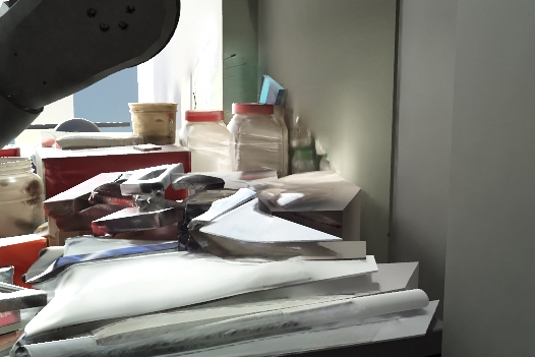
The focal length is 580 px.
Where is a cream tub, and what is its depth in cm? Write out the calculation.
Pixel: (156, 118)
Edge pixels: (132, 124), (175, 124)
Span in pixels = 175 − 132 = 43 px
Actual span ≈ 10.8 cm
Distance from the camera = focal length × actual span / span in pixels = 580 × 10.8 / 43 = 145.7 cm
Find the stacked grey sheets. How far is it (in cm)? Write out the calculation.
Pixel: (325, 305)
Edge pixels: (37, 311), (417, 274)
Span in pixels = √((417 − 37)² + (311 − 274)²) = 382 px
Actual span ≈ 57.7 cm
Distance from the camera = focal length × actual span / span in pixels = 580 × 57.7 / 382 = 87.6 cm
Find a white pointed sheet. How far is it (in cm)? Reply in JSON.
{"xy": [226, 236], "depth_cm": 91.1}
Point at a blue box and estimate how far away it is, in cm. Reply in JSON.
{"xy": [273, 87], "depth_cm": 156.5}
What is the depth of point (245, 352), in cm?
76.6
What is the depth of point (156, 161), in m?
1.34
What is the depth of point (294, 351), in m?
0.78
